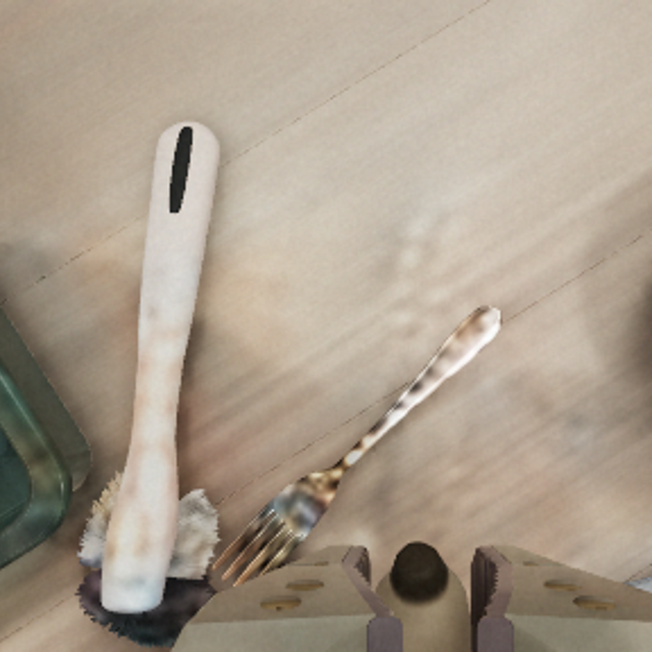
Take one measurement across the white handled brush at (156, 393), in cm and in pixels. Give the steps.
Physical span: about 25.9 cm
Endpoints: (143, 644), (171, 127)
Apparent span = sqrt((171 - 143)^2 + (644 - 127)^2) = 518 px
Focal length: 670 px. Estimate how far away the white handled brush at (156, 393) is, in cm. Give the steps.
Distance from the camera = focal length * physical span / apparent span = 670 * 25.9 / 518 = 33.5 cm
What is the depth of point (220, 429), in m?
0.356
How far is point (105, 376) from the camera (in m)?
0.357
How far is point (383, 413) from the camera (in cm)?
35.6
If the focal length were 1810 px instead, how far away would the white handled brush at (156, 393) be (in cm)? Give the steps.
Distance from the camera = focal length * physical span / apparent span = 1810 * 25.9 / 518 = 90.5 cm
